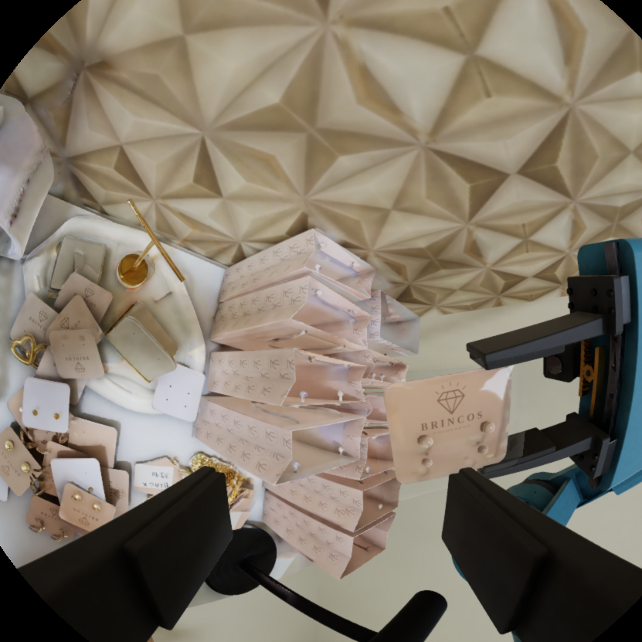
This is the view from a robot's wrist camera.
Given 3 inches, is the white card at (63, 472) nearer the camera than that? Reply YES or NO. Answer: NO.
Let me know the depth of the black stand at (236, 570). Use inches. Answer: 9.9 inches.
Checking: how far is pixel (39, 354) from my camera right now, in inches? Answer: 6.4 inches.
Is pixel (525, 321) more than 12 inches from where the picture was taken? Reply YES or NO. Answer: YES.
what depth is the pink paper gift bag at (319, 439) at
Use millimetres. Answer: 291 millimetres.
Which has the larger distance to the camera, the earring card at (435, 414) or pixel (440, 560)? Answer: Pixel (440, 560).
